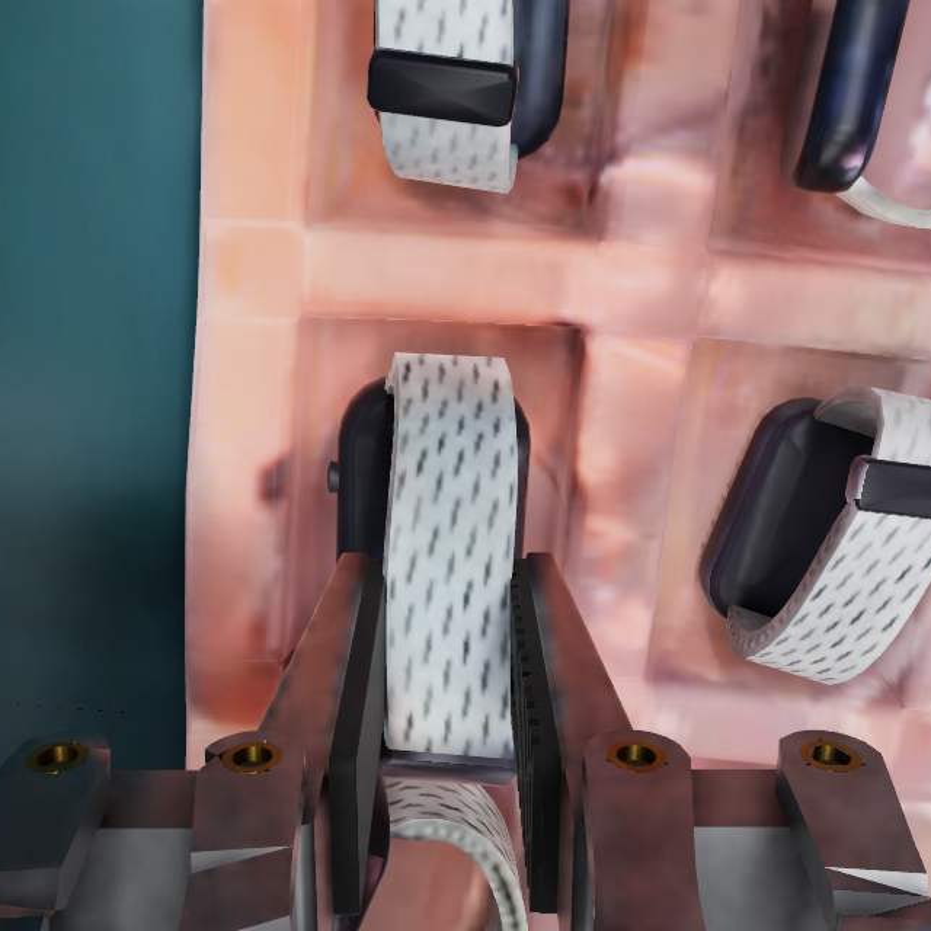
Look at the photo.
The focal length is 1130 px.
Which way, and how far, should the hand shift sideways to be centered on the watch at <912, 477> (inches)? 3.2 inches right to line up with the watch at <912, 477>.
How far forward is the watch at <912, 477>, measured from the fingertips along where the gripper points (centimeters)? Roughly 1.8 centimeters ahead of the tips.
